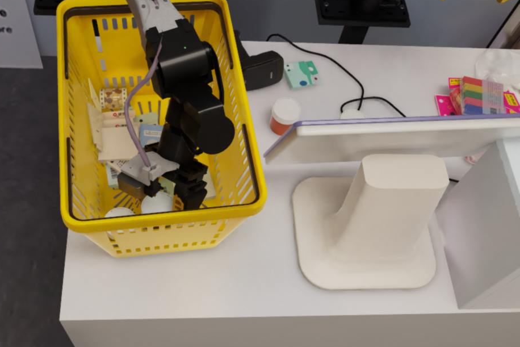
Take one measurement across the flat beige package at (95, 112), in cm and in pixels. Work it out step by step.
Real span ≈ 13.0 cm
Edge pixels: (90, 81), (102, 151)
Span in the image = sqrt((102 - 90)^2 + (151 - 81)^2) = 71 px
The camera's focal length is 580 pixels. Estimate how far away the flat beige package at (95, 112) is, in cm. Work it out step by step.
Depth = focal length * real span / span in the image = 580 * 13.0 / 71 = 106.2 cm
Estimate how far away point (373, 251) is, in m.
0.969
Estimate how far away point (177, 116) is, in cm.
82.5
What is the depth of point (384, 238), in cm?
93.7
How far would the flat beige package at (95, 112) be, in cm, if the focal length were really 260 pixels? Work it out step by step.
Depth = focal length * real span / span in the image = 260 * 13.0 / 71 = 47.6 cm
